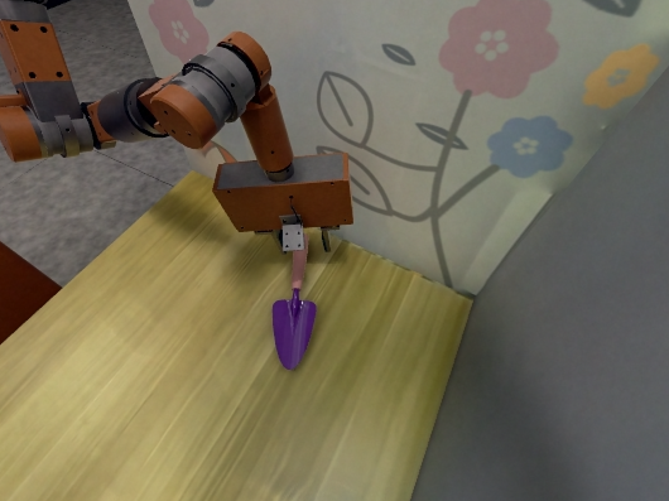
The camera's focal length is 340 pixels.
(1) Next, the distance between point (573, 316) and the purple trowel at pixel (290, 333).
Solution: 36.5 cm
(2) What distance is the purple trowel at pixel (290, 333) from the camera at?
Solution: 50.6 cm
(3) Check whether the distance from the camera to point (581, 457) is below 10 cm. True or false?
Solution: false
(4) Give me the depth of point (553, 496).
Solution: 17.4 cm
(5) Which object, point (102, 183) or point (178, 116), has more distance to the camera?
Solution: point (102, 183)
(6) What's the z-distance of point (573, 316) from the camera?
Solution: 22.7 cm
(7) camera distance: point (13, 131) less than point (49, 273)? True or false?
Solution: true
